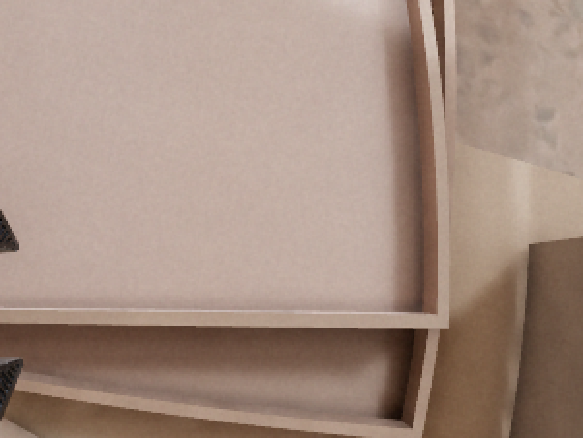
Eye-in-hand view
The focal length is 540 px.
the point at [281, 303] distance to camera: 22.5 cm
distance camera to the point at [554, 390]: 23.8 cm
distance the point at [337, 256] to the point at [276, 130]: 6.0 cm
